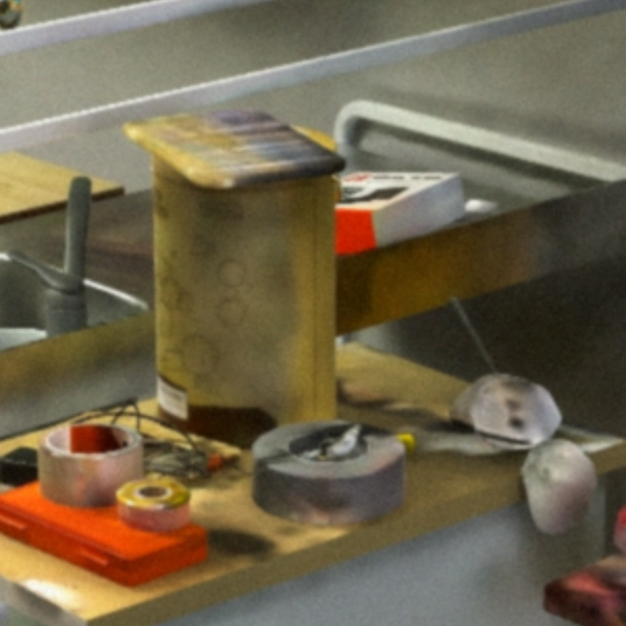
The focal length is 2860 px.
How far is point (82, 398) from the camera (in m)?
2.974
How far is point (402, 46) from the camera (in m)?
3.143
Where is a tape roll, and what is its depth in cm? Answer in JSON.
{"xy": [102, 452], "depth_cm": 263.7}
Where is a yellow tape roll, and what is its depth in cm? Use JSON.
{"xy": [152, 506], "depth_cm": 250.2}
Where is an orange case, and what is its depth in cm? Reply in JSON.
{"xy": [55, 531], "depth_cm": 252.7}
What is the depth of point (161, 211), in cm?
275.7
